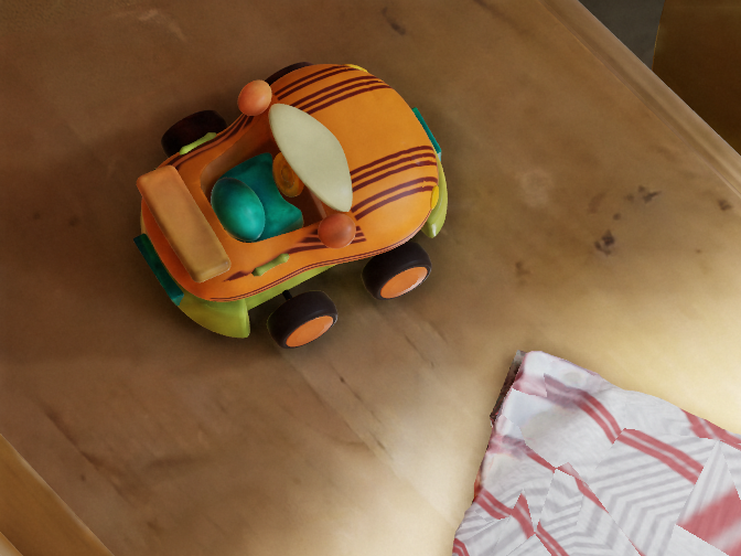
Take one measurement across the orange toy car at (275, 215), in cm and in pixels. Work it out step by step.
Physical span ≈ 12.1 cm
Endpoints: (157, 279), (430, 133)
Span in pixels = sqrt((430 - 157)^2 + (279 - 133)^2) = 310 px
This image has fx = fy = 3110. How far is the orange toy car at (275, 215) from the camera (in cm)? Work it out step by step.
Depth = focal length * physical span / span in pixels = 3110 * 12.1 / 310 = 121.4 cm
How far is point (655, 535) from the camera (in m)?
1.19
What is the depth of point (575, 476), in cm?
119.7
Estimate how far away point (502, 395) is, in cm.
121.4
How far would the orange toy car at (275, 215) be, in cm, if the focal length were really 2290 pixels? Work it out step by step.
Depth = focal length * physical span / span in pixels = 2290 * 12.1 / 310 = 89.4 cm
